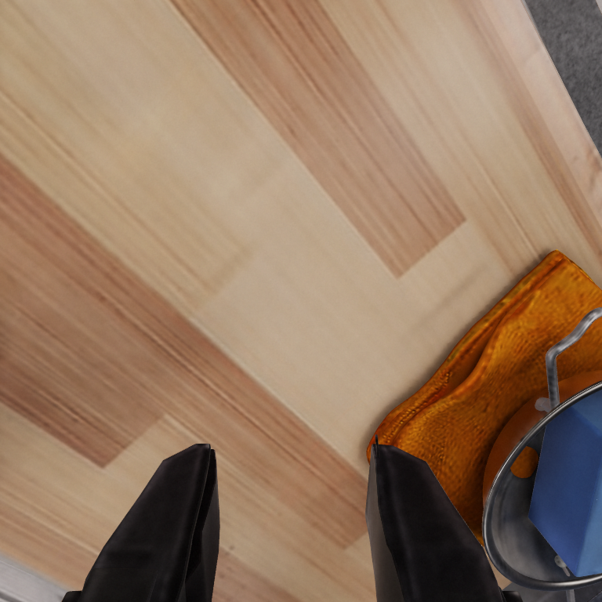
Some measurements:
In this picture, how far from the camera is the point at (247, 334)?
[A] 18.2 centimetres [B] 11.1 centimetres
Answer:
[A] 18.2 centimetres
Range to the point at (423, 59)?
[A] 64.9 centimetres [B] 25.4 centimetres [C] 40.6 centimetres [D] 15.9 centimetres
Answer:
[D] 15.9 centimetres
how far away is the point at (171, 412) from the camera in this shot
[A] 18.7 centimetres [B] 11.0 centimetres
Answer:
[A] 18.7 centimetres
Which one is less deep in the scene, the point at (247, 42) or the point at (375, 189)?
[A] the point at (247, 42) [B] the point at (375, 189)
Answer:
[A] the point at (247, 42)
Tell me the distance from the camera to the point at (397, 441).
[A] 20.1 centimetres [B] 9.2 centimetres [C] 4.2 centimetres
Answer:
[A] 20.1 centimetres
